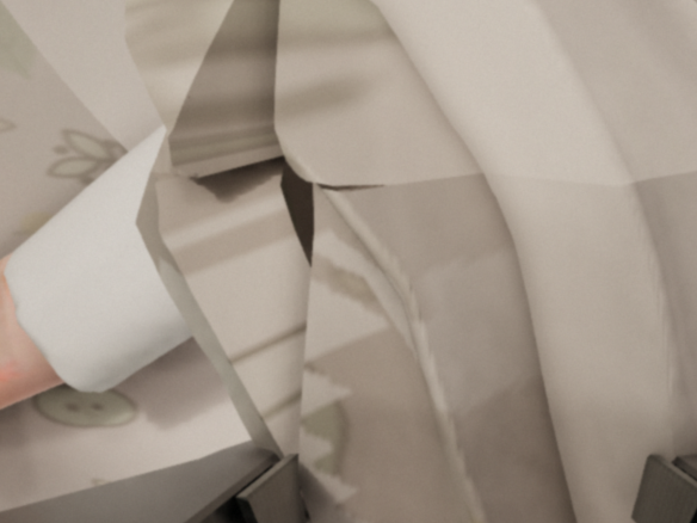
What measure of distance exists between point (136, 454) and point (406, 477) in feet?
0.640

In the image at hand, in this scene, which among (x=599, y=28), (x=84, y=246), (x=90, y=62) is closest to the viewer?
(x=599, y=28)

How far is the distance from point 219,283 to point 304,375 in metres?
0.014

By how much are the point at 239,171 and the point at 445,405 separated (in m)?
0.035

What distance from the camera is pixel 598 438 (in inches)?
5.87

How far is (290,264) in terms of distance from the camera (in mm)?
152

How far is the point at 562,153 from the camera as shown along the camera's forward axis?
0.129 metres

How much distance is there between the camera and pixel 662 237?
0.440 feet

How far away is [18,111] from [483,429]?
21.5cm

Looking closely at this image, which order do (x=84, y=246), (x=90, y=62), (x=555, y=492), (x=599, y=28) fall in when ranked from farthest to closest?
(x=90, y=62) → (x=84, y=246) → (x=555, y=492) → (x=599, y=28)

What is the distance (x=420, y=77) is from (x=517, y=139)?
0.037ft

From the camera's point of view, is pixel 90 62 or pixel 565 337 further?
pixel 90 62

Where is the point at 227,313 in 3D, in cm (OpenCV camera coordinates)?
(-1.3, 0.6, 15.1)

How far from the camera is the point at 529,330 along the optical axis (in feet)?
0.463

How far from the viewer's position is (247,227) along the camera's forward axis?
0.151m

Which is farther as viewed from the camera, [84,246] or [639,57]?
[84,246]

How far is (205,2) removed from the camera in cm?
14.3

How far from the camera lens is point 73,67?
1.082 ft

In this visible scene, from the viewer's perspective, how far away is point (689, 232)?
137 mm

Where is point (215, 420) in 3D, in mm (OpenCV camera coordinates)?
(-31, 38, 335)

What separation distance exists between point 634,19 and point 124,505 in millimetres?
66

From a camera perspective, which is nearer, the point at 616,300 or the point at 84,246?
the point at 616,300

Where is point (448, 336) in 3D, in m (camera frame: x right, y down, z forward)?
(0.009, 0.007, 0.133)
